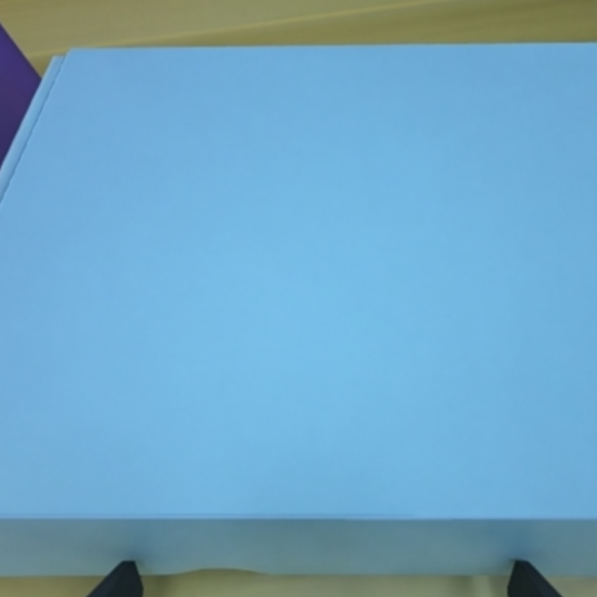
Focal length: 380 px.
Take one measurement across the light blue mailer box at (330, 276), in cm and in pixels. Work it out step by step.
True size: about 17.3 cm
Edge pixels: (330, 45), (330, 575)
Size in pixels = 575 - 45 = 530 px
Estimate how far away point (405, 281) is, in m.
0.10
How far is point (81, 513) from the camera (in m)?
0.08
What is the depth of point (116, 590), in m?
0.09
